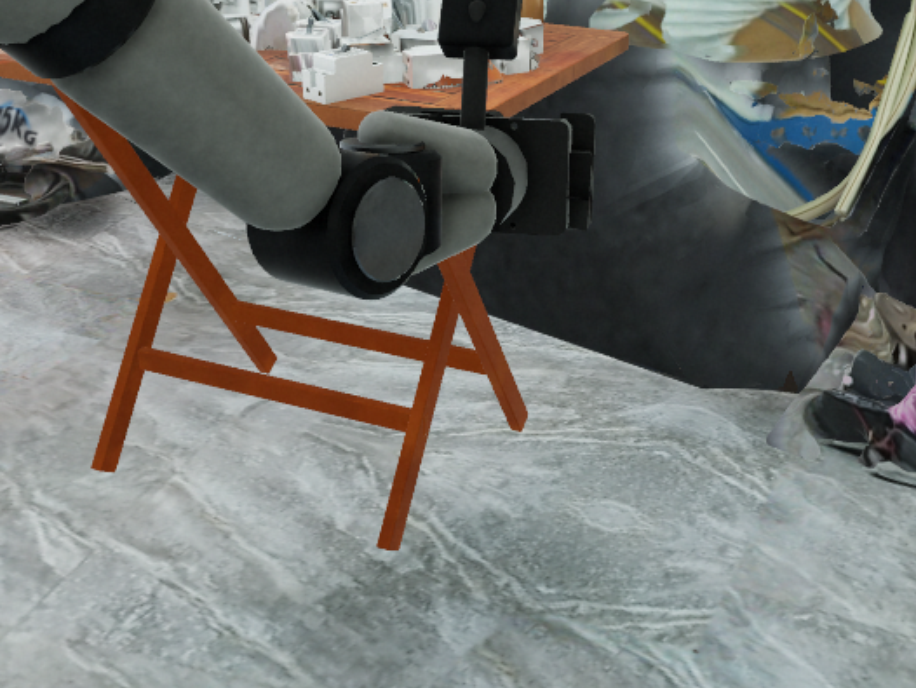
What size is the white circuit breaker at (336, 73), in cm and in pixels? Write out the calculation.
True size ≈ 7.5 cm
Edge pixels: (303, 81), (381, 64)
Apparent size = sqrt((381 - 303)^2 + (81 - 64)^2) = 80 px
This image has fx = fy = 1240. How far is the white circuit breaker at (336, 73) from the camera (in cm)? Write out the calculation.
Distance = focal length * true size / apparent size = 1240 * 7.5 / 80 = 116.2 cm
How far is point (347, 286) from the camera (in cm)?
53.3
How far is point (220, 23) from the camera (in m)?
0.46
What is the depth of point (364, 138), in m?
0.60
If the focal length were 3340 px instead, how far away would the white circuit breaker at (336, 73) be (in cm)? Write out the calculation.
Distance = focal length * true size / apparent size = 3340 * 7.5 / 80 = 313.1 cm
